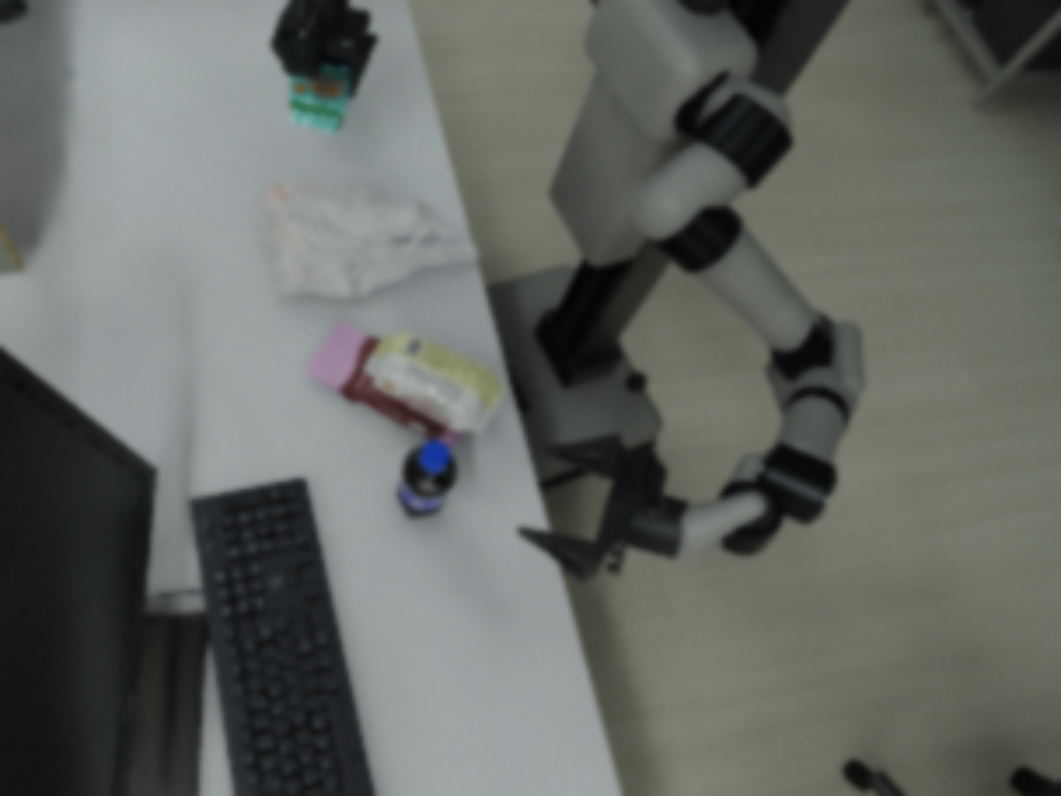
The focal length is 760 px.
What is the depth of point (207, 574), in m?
0.85
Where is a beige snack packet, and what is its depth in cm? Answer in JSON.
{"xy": [455, 389], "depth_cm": 90.3}
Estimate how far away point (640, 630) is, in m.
1.64
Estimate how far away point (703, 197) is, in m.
0.85
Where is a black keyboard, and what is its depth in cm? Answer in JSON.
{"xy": [315, 734], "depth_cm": 78.6}
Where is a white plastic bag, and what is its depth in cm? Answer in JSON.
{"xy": [333, 235], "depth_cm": 104.3}
